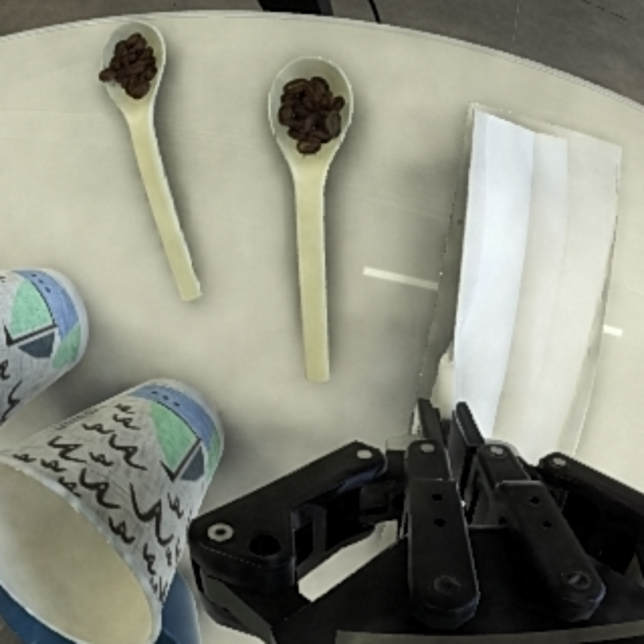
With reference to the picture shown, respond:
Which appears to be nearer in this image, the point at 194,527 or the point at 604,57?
the point at 194,527

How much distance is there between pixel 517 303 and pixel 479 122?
83 mm

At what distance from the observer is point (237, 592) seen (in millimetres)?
73

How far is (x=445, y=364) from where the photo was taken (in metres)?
0.155

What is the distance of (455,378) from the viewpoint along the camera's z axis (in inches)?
5.91

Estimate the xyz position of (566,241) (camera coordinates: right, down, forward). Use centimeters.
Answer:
(11.0, -3.8, 17.3)

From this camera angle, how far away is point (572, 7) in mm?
812

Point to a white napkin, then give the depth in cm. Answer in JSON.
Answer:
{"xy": [556, 217], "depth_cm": 17.0}

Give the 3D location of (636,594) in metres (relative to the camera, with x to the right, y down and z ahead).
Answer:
(0.064, 0.056, 0.059)

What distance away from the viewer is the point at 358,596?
6.8 cm

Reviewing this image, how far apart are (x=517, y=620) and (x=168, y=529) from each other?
0.115 meters

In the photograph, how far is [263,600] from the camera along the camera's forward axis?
0.071 meters

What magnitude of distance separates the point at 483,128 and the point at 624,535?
14.2cm

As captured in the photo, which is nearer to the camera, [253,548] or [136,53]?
[253,548]

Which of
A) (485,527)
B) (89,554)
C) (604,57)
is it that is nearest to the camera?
(485,527)

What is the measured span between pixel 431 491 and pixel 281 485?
0.115 feet

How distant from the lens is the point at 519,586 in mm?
66

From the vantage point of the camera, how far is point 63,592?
0.447ft
